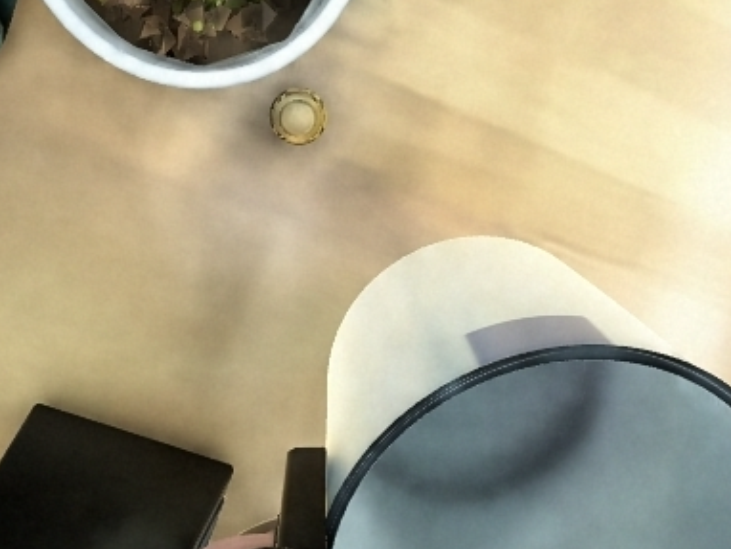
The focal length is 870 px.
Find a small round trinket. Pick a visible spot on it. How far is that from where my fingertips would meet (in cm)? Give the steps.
Where the fingertips would meet: at (508, 470), depth ≈ 16.6 cm
Small round trinket: at (299, 111), depth ≈ 24.1 cm
Ahead = object depth - fingertip depth = 24.1 - 16.6 = 7.5 cm
Right of the fingertips ≈ -4.4 cm
Down from the fingertips ≈ -8.9 cm
Straight-line distance = sqrt(ahead^2 + right^2 + down^2) = sqrt(7.5^2 + (-4.4)^2 + (-8.9)^2) = 12.4 cm
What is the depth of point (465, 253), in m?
0.188
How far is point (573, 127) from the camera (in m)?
0.270
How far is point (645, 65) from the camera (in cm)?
26.6
